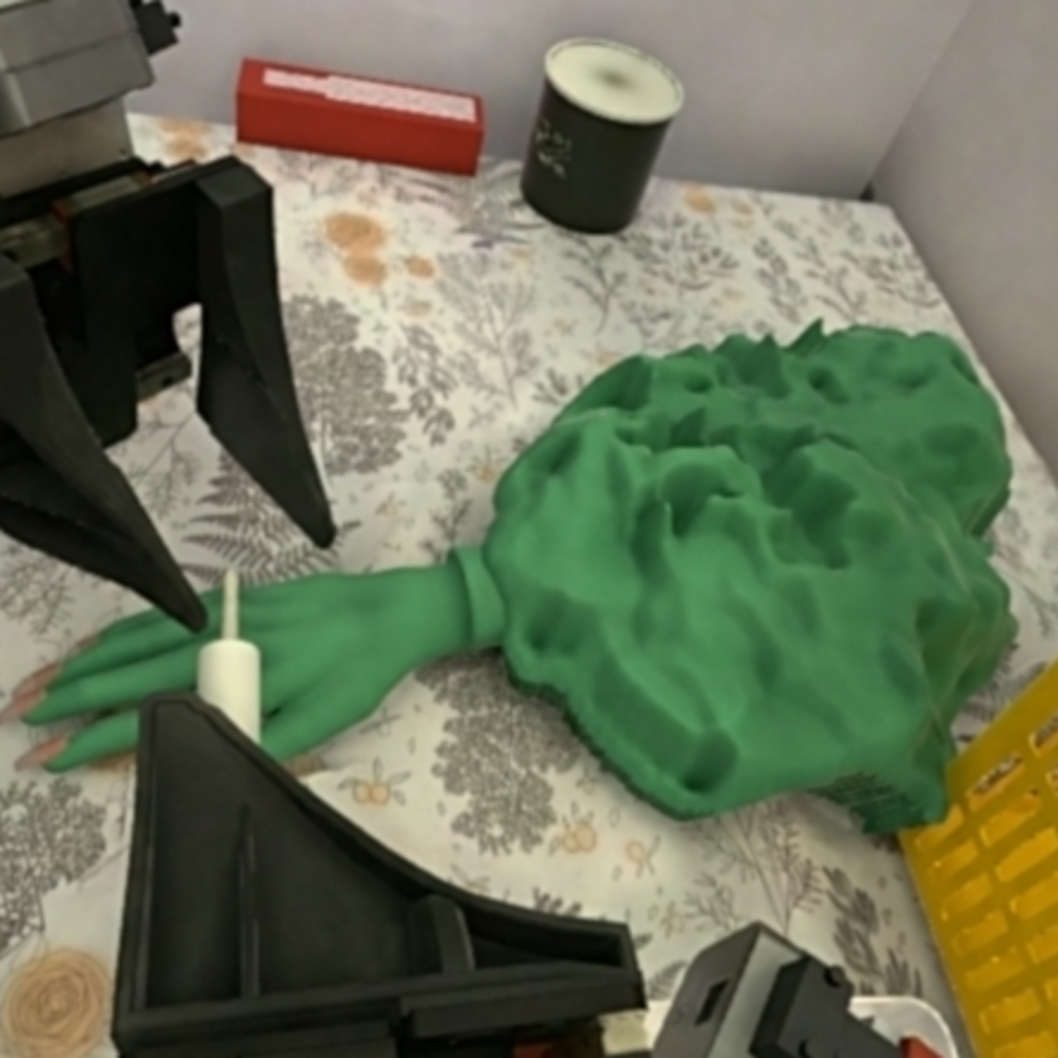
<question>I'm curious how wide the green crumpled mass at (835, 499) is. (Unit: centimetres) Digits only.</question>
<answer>28.3</answer>
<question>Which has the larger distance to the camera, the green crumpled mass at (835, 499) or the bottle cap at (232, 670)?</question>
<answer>green crumpled mass</answer>
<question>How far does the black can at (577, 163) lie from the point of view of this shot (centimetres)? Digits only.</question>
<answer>67.0</answer>
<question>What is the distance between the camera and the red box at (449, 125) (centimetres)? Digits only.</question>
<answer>69.6</answer>
